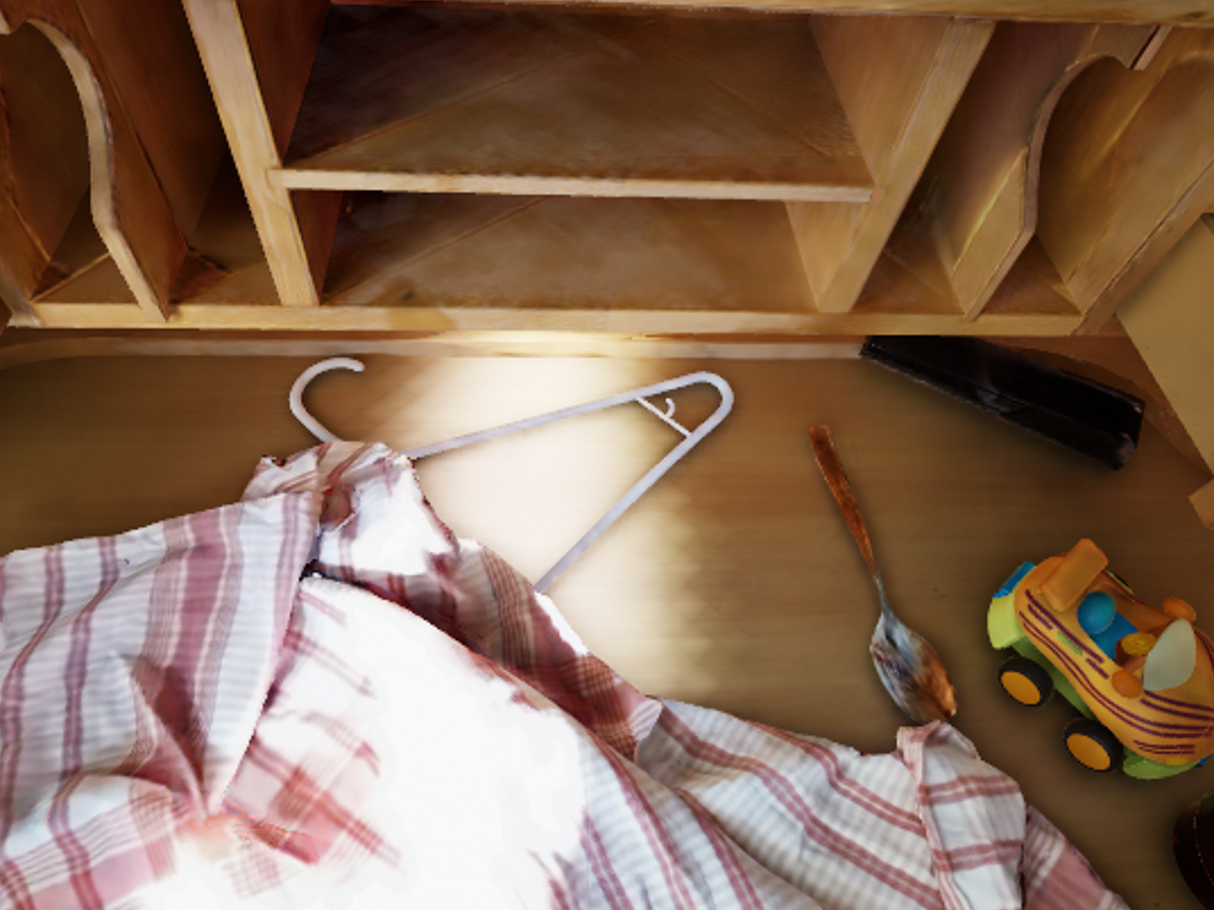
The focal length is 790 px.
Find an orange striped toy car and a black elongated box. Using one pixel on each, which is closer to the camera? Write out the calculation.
Orange striped toy car: at (1108, 675), depth ≈ 41.7 cm
Black elongated box: at (1033, 408), depth ≈ 55.2 cm
Compare the depths: 41.7 < 55.2
Answer: orange striped toy car
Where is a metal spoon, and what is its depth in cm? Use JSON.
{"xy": [927, 689], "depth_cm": 44.9}
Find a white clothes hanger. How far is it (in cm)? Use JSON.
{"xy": [420, 453], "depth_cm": 52.4}
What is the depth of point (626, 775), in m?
0.383
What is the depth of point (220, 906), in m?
0.355
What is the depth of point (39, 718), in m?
0.415
